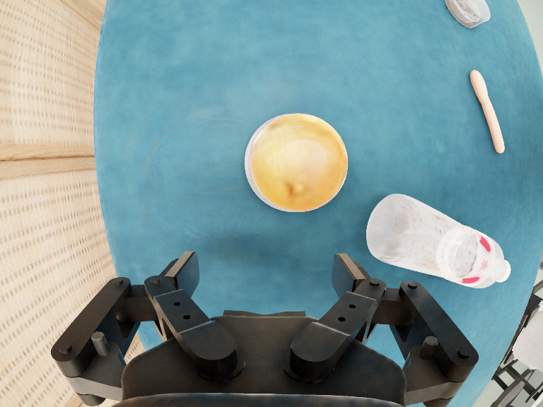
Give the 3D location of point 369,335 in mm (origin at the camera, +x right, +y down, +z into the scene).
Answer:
(44, 59, 90)

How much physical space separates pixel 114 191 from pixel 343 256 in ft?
0.709

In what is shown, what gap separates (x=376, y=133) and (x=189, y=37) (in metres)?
0.202

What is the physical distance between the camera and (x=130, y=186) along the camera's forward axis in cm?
20.4

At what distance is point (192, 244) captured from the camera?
0.216 m

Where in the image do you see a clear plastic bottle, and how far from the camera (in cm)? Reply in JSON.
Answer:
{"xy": [415, 243], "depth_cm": 15.7}

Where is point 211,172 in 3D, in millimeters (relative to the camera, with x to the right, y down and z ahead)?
(-53, -27, 205)

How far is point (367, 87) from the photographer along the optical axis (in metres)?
0.196

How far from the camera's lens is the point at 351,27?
0.184m

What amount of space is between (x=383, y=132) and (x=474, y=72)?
164 mm

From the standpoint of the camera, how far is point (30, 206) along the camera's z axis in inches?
11.16

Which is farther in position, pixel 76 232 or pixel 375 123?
pixel 76 232

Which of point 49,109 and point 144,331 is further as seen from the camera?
point 49,109

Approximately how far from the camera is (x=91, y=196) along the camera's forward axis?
0.486 meters

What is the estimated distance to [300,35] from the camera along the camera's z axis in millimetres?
186

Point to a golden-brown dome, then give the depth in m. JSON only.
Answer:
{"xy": [317, 163], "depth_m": 0.158}

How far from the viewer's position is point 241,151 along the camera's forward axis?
0.666 feet

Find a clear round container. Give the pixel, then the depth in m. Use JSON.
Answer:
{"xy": [469, 22], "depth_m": 0.167}

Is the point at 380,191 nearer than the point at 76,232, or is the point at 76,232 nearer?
the point at 380,191

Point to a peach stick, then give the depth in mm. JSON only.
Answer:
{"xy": [477, 87], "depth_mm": 186}

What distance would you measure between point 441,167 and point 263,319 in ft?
0.795
